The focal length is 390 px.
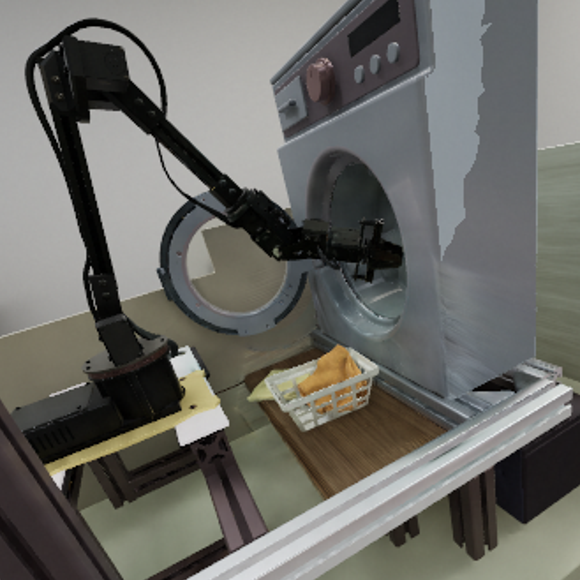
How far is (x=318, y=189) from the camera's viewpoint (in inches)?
25.51

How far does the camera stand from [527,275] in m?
0.459

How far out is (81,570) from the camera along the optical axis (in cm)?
24.0

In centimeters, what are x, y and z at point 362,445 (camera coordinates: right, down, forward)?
(9.7, 20.5, 46.6)

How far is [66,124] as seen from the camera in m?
0.445

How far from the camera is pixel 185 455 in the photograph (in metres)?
0.707

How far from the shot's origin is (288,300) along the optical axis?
71.1cm

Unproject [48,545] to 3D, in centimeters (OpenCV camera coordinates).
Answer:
(-14.8, 16.1, 23.1)

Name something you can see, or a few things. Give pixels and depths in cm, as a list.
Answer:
- white basket (304,418): 55.8 cm
- washing machine (452,157): 39.4 cm

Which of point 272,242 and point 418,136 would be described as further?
point 272,242

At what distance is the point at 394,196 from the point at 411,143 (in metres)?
0.061

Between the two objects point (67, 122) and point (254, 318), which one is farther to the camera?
point (254, 318)

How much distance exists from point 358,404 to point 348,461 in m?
0.118

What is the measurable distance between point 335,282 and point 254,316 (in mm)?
158

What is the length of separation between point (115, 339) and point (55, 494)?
0.196m

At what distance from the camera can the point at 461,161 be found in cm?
39.8

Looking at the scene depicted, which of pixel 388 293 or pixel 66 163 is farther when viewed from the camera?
pixel 388 293

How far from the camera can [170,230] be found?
0.675 m
